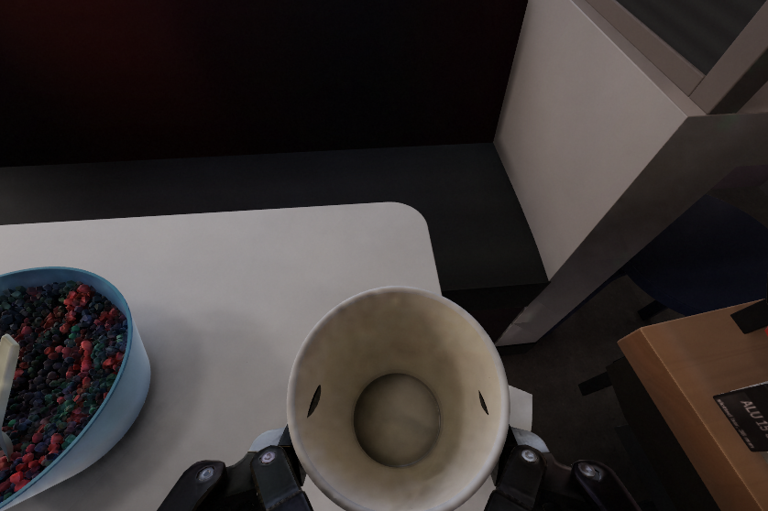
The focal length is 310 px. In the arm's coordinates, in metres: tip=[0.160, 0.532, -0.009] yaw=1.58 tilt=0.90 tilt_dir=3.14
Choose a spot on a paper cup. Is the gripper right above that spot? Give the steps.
Paper cup: pixel (373, 429)
Spot straight below the gripper: (395, 409)
Offset right in the image ≈ -0.016 m
Offset up in the image ≈ -0.013 m
Image right, in the arm's axes = (cos(yaw), sin(yaw)) = (cos(1.58), sin(1.58)) = (-0.009, 1.000)
Image up, in the arm's axes = (-sin(yaw), cos(yaw)) = (-1.000, -0.009)
Move = offset right × image right + offset up × image up = -0.016 × (-0.009, 1.000) + (-0.013) × (-1.000, -0.009) = (0.013, -0.016) m
Goal = tip + move = (0.160, 0.532) + (0.013, -0.016) = (0.173, 0.516) m
Distance to move = √(0.013² + (-0.016)²) = 0.021 m
Lined up (within 0.02 m)? 0.021 ≥ 0.02, so no
